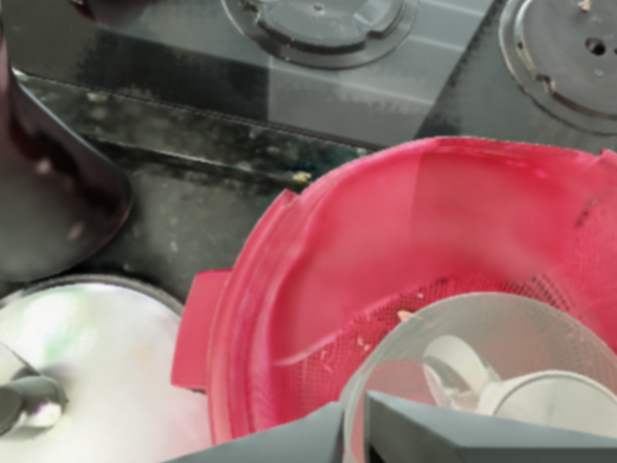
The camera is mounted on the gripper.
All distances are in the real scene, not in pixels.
The estimated distance from the spot at pixel (279, 50) to the spot at pixel (429, 261) is 18.9 centimetres.
Of the dark cylindrical knob at (36, 396) and the spot at pixel (367, 21), the camera is closer to the dark cylindrical knob at (36, 396).
The distance from the camera to the spot at pixel (198, 387) is 19.2 centimetres.
